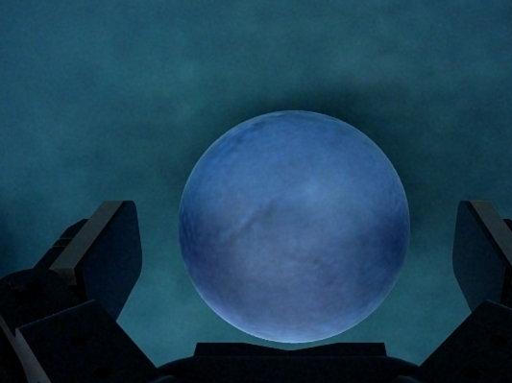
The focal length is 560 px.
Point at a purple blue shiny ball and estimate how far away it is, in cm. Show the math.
Pixel: (258, 247)
Endpoints: (177, 226), (410, 226)
Size in the image = 410 - 177 = 233 px
Actual size ≈ 5.7 cm
Depth = focal length · actual size / size in the image = 560 · 5.7 / 233 = 13.7 cm
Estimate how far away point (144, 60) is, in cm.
16.7
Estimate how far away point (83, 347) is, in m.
0.08
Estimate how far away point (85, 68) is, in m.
0.17
